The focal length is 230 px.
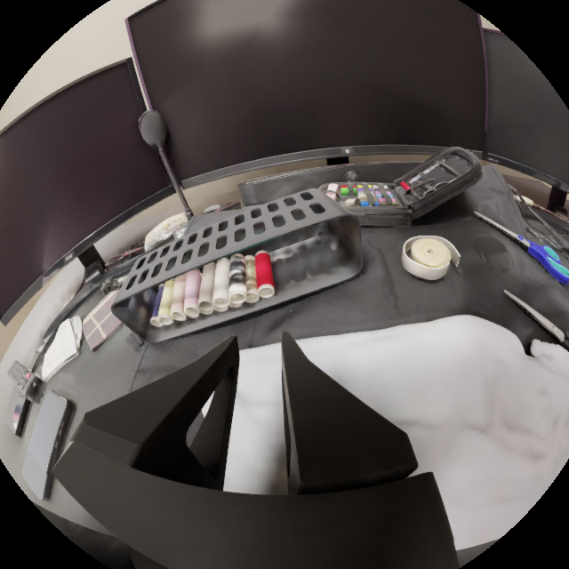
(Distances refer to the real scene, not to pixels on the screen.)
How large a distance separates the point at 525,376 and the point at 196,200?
81.1cm

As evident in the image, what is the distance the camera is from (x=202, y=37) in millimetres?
193

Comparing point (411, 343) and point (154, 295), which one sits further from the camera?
point (154, 295)

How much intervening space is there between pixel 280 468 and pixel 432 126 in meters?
0.52

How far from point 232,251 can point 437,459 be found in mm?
204

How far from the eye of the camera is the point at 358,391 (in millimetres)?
136

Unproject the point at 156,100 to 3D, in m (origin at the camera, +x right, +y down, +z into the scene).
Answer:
(-0.222, -0.319, 0.262)

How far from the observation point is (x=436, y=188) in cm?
24.2

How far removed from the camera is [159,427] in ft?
0.11

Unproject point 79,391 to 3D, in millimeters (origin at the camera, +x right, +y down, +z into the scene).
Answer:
(-280, 146, 200)

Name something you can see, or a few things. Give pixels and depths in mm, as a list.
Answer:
- grey-blue rectangular slab (53, 404): 170 mm
- red thread spool (262, 276): 235 mm
- blue scissors (535, 251): 185 mm
- black sewing kit case (387, 214): 262 mm
- thread spool box (295, 240): 278 mm
- cream roll (434, 248): 205 mm

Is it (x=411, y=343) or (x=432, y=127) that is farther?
(x=432, y=127)

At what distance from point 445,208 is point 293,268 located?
25.2 cm

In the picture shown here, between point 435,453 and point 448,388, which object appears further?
point 448,388

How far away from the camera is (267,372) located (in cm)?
16.8

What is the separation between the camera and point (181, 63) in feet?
0.73

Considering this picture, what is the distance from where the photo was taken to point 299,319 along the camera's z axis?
22.4 centimetres

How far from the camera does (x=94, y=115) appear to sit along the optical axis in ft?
0.71
